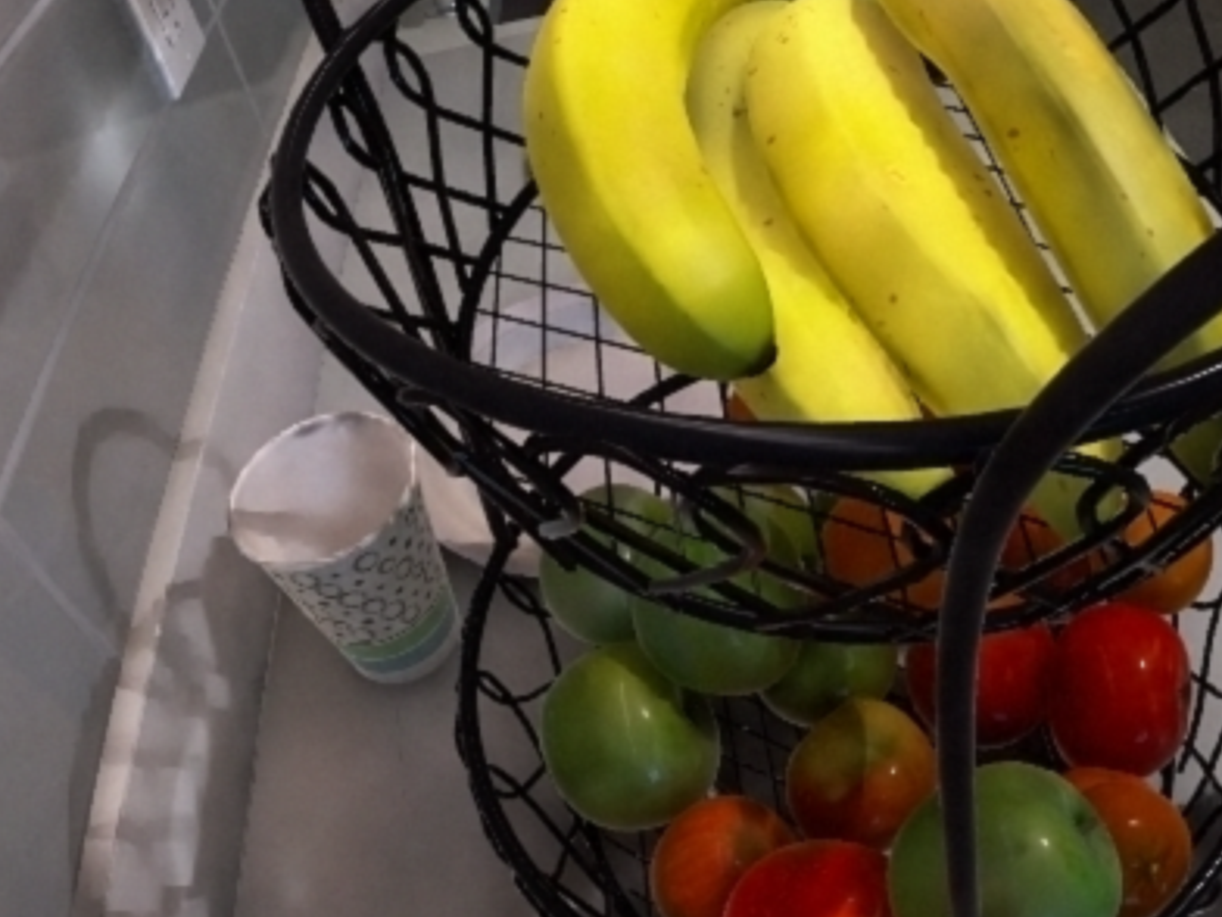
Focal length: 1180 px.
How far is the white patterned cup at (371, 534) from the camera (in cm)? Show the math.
True span ≈ 7.7 cm
Opposite edges: (299, 607), (420, 486)
Apparent span = sqrt((420 - 299)^2 + (607 - 486)^2) = 171 px
Depth = focal length * true span / apparent span = 1180 * 7.7 / 171 = 53.1 cm
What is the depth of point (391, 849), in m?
0.507
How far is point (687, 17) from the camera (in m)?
0.274
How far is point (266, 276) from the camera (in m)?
0.658
